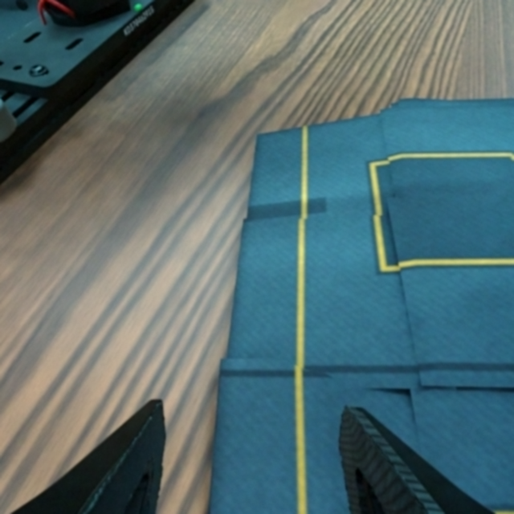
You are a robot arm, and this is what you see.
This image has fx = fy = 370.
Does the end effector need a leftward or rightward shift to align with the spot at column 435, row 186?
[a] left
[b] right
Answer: b
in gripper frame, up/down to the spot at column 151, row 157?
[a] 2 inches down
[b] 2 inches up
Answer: b
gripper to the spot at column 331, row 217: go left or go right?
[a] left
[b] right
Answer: b
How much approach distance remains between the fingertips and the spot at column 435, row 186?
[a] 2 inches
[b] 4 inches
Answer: b
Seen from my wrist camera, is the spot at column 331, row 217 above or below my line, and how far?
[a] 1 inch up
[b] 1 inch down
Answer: a
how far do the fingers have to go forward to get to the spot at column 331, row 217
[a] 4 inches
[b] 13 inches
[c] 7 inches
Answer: a
